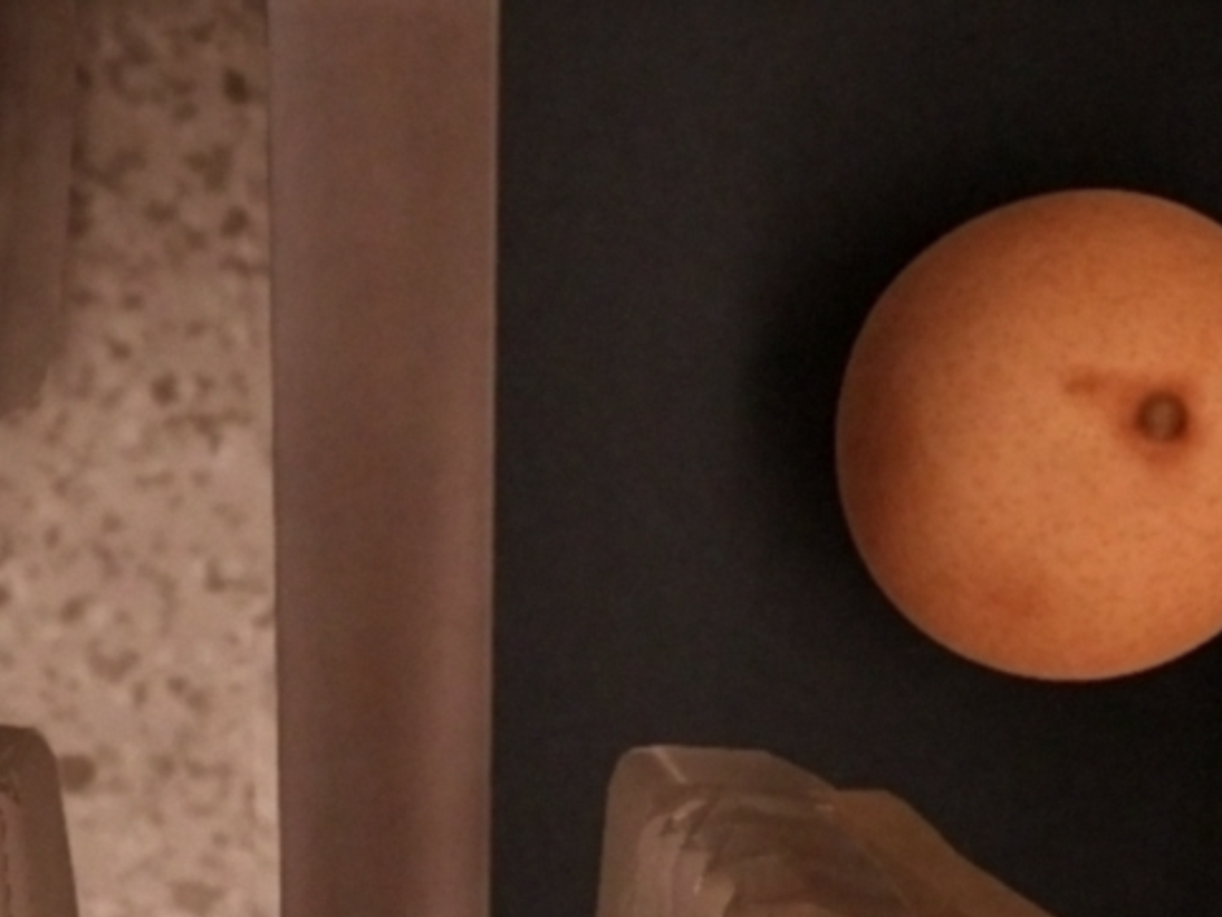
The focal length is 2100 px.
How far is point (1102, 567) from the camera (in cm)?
23.3
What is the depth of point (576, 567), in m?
0.290
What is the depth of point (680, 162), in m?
0.276
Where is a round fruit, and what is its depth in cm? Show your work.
Pixel: (1109, 354)
Edges: (1080, 190), (1080, 679)
Size in the image = 679 − 190 = 489 px
True size ≈ 5.7 cm
Distance = focal length × true size / size in the image = 2100 × 5.7 / 489 = 24.5 cm
